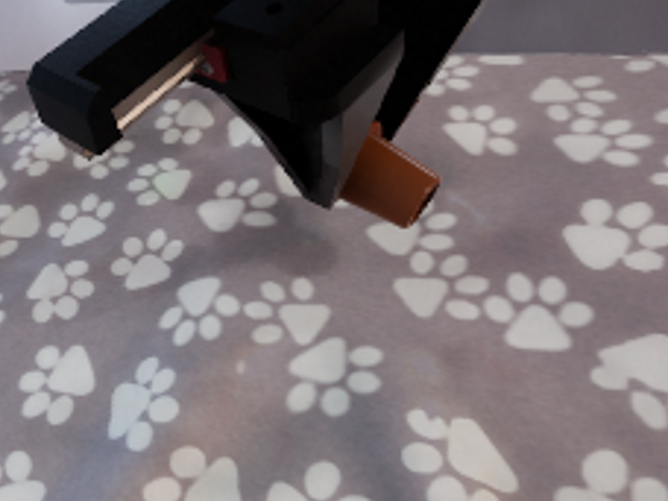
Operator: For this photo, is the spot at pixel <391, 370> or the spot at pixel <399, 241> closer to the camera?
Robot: The spot at pixel <391, 370>.
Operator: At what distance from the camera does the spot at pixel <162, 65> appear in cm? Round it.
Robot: Roughly 10 cm.
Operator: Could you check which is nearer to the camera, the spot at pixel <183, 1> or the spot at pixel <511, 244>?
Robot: The spot at pixel <183, 1>.
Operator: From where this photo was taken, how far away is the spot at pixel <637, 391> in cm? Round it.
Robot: Roughly 18 cm.
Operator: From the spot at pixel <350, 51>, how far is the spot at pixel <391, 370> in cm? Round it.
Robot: Roughly 11 cm.
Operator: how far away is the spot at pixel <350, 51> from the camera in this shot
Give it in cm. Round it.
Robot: Roughly 11 cm.
